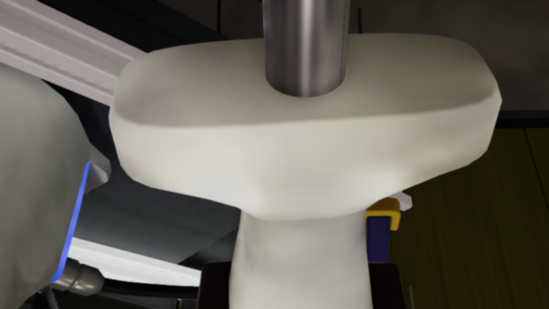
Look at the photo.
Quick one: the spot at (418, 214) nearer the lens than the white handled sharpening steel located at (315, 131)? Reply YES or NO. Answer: NO.
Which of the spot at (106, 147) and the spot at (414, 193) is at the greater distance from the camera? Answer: spot at (414, 193)
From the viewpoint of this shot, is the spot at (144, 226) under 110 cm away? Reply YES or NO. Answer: YES.
